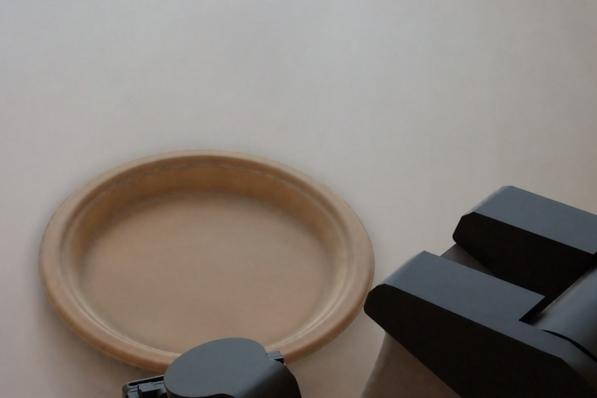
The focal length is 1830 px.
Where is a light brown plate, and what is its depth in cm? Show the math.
Location: (279, 244)
Endpoints: (38, 271), (372, 247)
Size in the image = √((372 − 38)² + (271 − 247)²) = 335 px
Actual size ≈ 22.8 cm
Depth = focal length × actual size ÷ size in the image = 1830 × 22.8 ÷ 335 = 124.5 cm
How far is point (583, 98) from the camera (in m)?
1.446
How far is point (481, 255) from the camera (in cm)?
81.5
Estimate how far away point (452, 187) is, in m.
1.355
